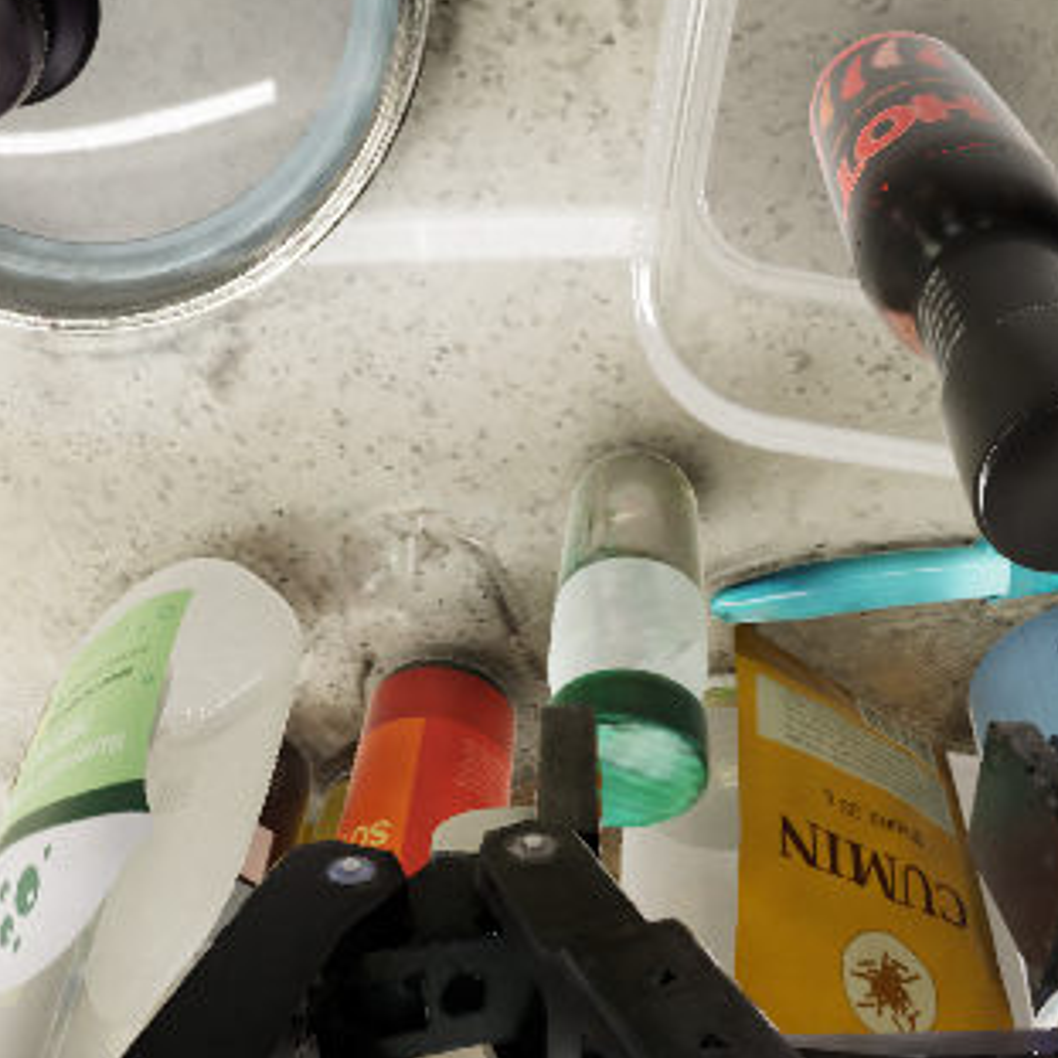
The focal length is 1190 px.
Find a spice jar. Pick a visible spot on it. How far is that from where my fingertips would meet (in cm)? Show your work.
Where the fingertips would meet: at (783, 763), depth ≈ 17.2 cm
Spice jar: at (648, 505), depth ≈ 32.8 cm
Ahead = object depth − fingertip depth = 32.8 − 17.2 = 15.6 cm
Right of the fingertips ≈ -1.2 cm
Down from the fingertips ≈ -6.1 cm
Distance = √(ahead² + right² + down²) = √(15.6² + (-1.2)² + (-6.1)²) = 16.8 cm
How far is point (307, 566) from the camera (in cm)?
39.1
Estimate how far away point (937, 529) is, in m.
0.37
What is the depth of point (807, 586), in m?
0.37
